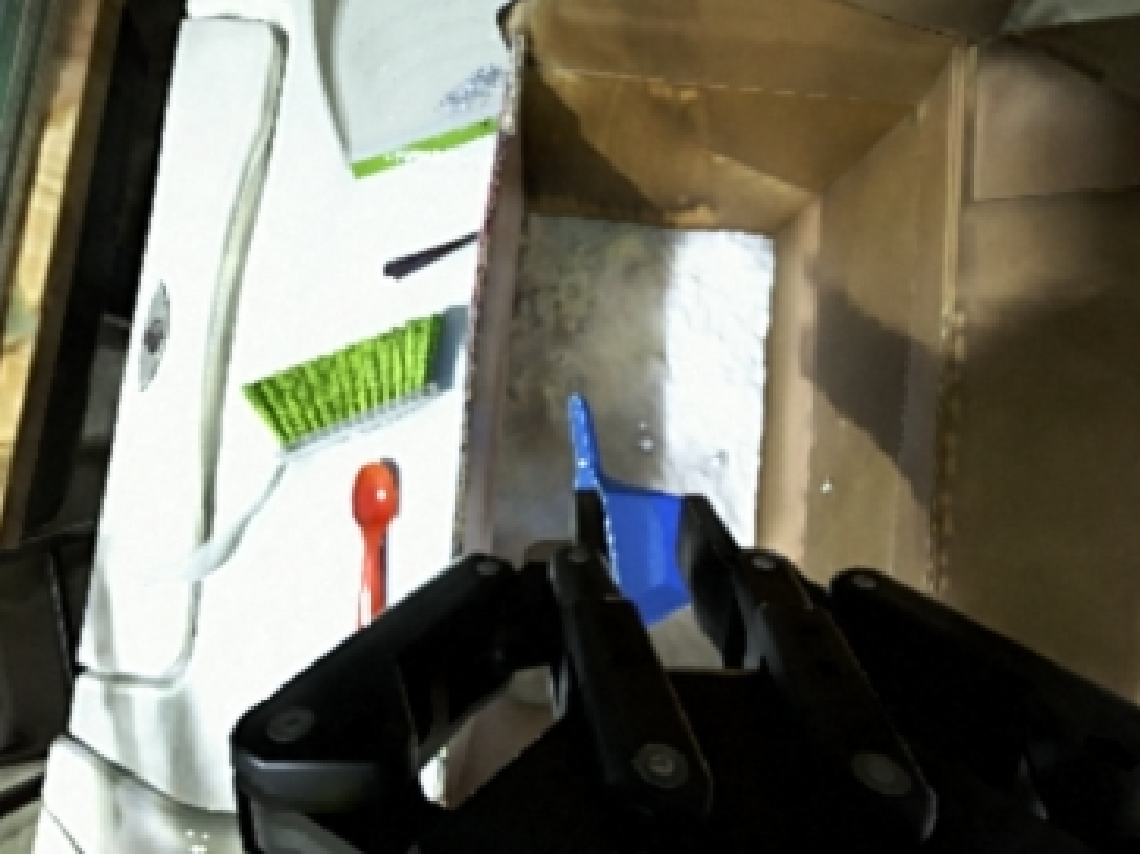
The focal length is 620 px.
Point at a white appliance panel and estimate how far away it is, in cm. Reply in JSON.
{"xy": [174, 378], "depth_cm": 49.2}
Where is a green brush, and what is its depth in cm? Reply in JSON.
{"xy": [378, 397], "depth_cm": 43.2}
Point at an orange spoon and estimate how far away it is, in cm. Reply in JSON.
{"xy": [365, 513], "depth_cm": 45.8}
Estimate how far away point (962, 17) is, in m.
0.19
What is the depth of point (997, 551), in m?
0.19
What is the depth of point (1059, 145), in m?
0.18
